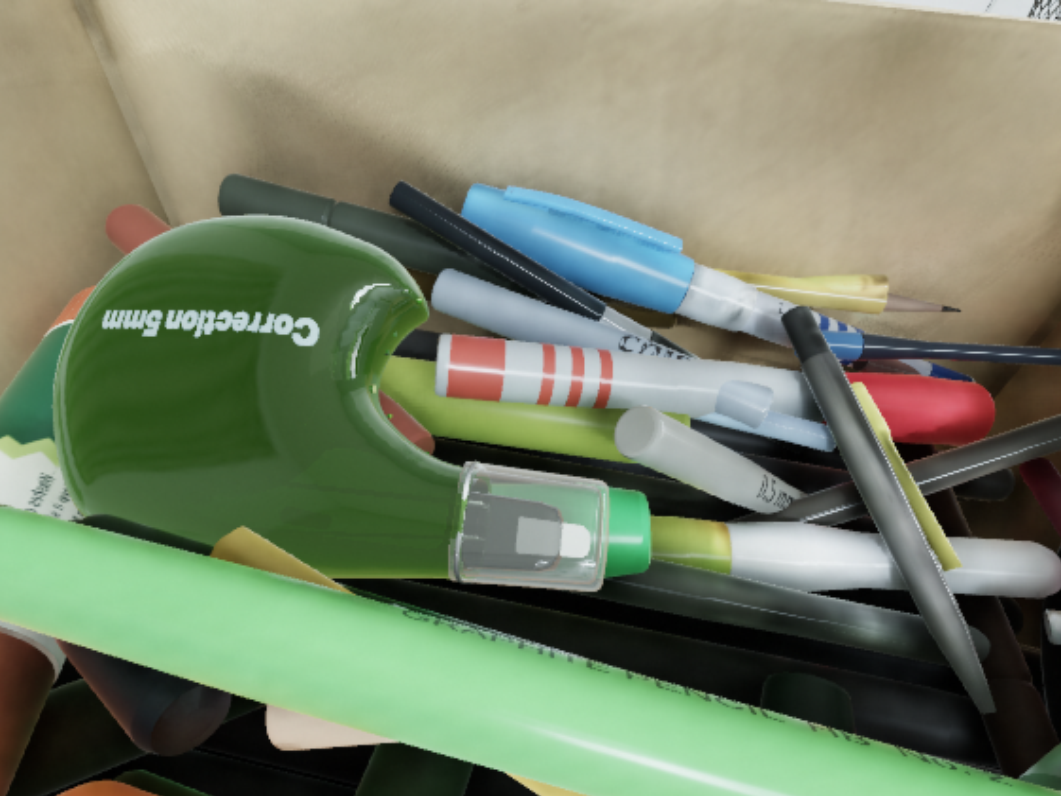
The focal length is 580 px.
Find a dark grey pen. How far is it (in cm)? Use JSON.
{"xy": [853, 407], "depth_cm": 10.2}
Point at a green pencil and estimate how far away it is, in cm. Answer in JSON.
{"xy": [269, 619], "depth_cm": 4.6}
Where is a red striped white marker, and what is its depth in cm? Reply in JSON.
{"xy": [556, 371], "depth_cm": 10.5}
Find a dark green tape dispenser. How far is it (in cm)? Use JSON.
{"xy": [292, 322], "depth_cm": 7.6}
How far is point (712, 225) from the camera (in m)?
0.129
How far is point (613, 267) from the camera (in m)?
0.121
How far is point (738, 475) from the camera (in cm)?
9.4
